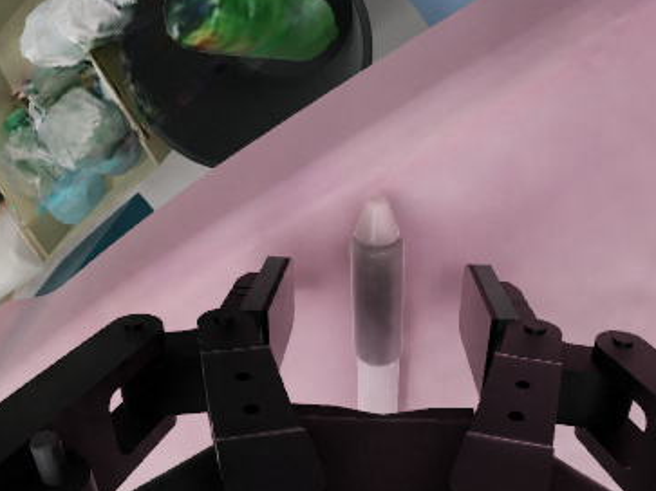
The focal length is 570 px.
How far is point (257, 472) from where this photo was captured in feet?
0.210

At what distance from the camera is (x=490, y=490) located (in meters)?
0.060

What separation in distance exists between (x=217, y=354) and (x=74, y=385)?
1.05 inches

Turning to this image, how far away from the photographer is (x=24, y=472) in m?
0.075

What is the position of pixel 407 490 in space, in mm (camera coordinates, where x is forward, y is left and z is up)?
(72, -10, -34)

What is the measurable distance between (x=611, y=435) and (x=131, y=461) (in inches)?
3.90

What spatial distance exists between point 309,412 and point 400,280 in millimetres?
75

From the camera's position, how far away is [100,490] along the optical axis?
9.4 centimetres

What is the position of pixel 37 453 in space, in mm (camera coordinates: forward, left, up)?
(75, 45, -32)

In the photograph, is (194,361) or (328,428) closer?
(328,428)

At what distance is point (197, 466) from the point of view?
0.250 ft

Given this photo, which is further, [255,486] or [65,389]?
[65,389]

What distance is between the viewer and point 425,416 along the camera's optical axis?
90 mm

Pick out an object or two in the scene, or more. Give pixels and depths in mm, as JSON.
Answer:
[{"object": "pen", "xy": [373, 325], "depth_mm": 164}]

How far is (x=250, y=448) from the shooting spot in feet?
0.224

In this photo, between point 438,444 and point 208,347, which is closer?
point 438,444

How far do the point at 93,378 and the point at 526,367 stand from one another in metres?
0.075

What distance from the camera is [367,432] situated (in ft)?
0.278
